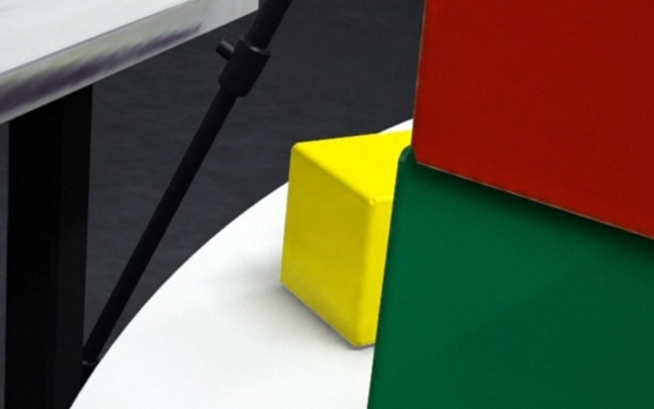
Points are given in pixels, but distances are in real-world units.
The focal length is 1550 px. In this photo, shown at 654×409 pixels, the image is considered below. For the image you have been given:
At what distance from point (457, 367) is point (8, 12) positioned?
0.649m

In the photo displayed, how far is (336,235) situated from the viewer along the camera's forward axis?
47.3cm

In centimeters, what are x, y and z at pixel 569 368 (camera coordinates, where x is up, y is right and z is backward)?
(-2.1, 3.1, -19.5)

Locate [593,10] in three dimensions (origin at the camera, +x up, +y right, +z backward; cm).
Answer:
(2.2, 3.0, -17.4)

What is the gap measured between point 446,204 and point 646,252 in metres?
0.027

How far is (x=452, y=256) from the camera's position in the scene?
7.88 inches

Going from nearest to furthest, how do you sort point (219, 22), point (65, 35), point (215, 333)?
point (215, 333), point (65, 35), point (219, 22)

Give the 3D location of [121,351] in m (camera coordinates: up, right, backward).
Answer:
(-0.043, -0.061, -0.460)

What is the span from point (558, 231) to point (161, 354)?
0.931 ft

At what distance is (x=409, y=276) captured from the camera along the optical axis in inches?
8.06

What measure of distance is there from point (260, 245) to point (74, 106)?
45.0 centimetres

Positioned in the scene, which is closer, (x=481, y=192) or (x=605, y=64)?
(x=605, y=64)

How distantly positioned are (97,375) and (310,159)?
9.4 centimetres

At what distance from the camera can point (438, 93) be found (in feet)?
0.618

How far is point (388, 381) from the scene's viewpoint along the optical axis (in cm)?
21.2

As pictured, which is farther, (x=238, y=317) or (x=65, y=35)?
(x=65, y=35)

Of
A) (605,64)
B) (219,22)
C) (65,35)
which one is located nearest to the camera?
(605,64)

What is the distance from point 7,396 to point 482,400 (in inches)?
34.41

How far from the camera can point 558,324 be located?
194mm

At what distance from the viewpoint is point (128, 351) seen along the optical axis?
1.510 feet

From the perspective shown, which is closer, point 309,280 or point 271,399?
point 271,399

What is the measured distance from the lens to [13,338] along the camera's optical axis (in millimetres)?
1022

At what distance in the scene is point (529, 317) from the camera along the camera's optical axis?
19.6 cm
